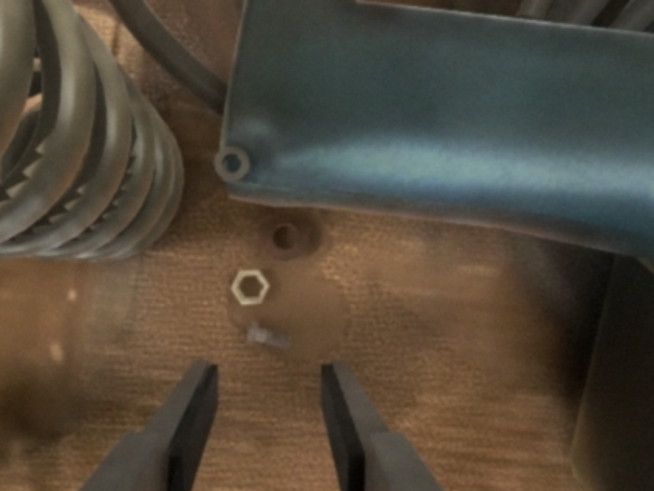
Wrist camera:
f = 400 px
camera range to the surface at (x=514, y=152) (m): 0.09
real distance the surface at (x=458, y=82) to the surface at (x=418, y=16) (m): 0.02
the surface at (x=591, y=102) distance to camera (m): 0.10
